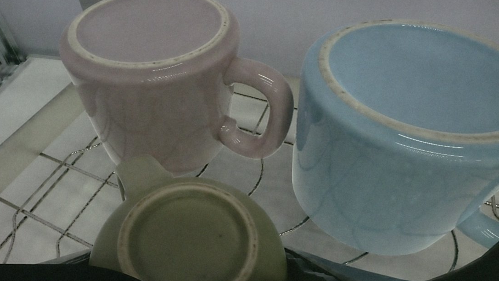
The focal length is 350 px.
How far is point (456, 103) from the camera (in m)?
0.14
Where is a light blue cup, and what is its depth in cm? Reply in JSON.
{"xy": [433, 107], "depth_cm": 14.0}
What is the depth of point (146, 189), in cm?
11.7
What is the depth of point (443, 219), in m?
0.15
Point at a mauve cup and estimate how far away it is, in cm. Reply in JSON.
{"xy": [119, 60], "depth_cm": 17.5}
